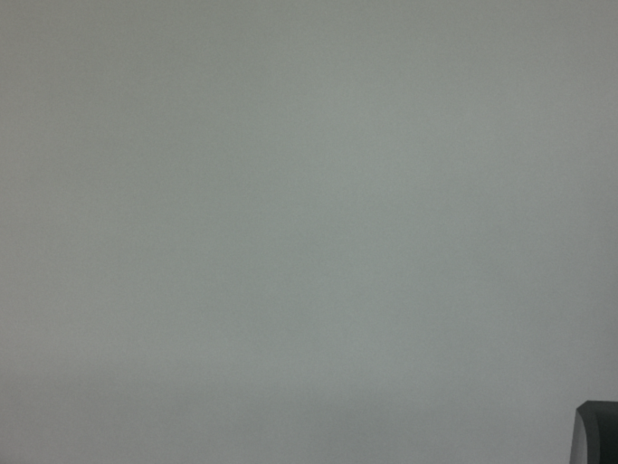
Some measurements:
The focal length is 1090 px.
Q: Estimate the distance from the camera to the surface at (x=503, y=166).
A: Depth: 26.1 centimetres.
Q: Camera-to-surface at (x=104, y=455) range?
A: About 26.5 centimetres from the camera.
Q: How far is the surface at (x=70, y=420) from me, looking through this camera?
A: Looks like 26.6 centimetres.
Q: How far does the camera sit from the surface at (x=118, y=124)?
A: 26.8 centimetres.
